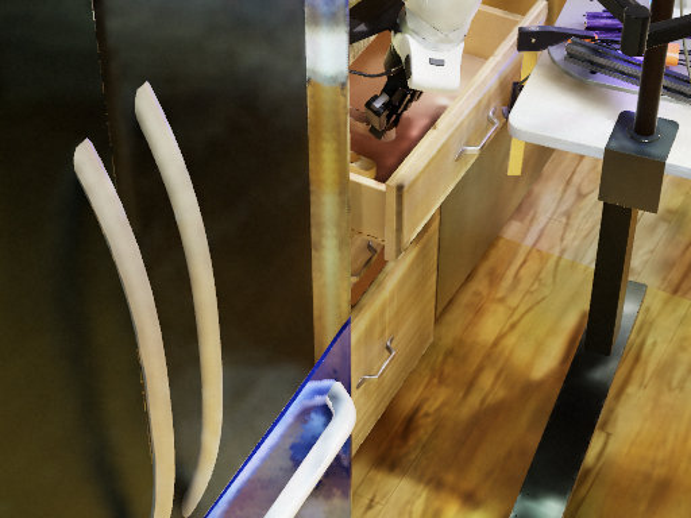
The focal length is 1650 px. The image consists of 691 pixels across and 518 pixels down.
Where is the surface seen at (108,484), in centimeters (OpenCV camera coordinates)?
(-23.2, 22.2, 161.3)

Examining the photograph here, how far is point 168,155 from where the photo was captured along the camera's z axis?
1452 mm

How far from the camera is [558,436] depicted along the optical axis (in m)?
2.74

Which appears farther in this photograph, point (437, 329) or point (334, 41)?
point (437, 329)

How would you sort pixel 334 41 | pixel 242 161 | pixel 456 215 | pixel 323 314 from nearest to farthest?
1. pixel 242 161
2. pixel 334 41
3. pixel 323 314
4. pixel 456 215

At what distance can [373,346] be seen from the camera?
102.06 inches

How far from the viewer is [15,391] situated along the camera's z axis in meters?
1.40

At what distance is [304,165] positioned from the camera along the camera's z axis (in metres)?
1.80

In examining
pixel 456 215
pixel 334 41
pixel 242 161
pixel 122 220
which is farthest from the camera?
pixel 456 215

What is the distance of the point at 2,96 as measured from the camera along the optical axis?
1.24 metres

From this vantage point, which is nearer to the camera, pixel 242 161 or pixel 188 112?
pixel 188 112

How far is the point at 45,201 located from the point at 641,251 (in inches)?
79.56

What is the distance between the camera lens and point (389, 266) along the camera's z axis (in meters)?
2.58

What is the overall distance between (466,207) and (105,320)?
1.44 m

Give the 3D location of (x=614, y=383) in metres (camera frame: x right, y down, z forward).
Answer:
(0.480, 0.222, 2.933)

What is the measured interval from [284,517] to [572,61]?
0.70m

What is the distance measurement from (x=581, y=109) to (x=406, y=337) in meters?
0.76

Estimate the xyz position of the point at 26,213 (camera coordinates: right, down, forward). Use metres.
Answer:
(-0.257, -0.036, 1.326)

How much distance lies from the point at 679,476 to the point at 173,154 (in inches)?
61.73

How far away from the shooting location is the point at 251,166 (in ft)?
5.51

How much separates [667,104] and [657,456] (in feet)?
2.96

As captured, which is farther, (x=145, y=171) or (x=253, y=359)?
(x=253, y=359)

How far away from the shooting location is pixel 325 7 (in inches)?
68.06
